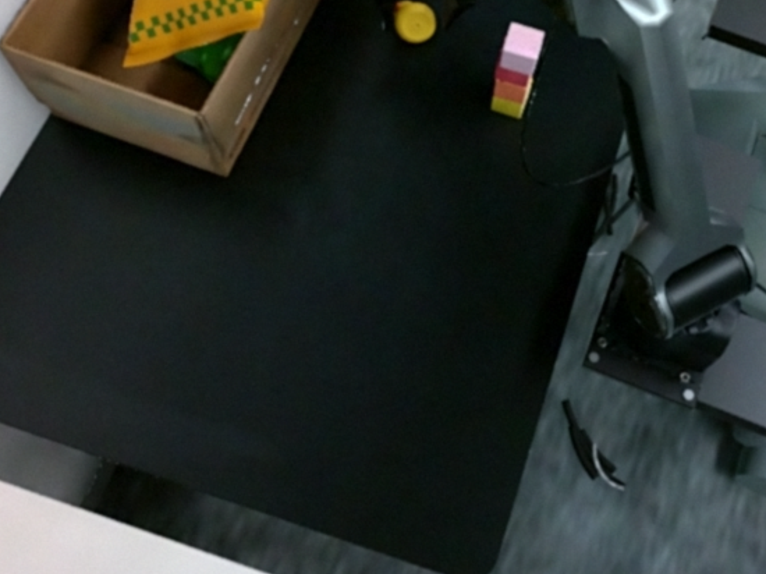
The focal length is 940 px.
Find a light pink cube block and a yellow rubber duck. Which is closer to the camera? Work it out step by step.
Light pink cube block: pixel (524, 59), depth: about 94.8 cm
Yellow rubber duck: pixel (414, 20), depth: about 107.1 cm
Comparison: 94.8 < 107.1
Answer: light pink cube block
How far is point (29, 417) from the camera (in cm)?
88.3
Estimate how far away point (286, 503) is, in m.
0.874
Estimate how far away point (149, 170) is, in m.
0.997
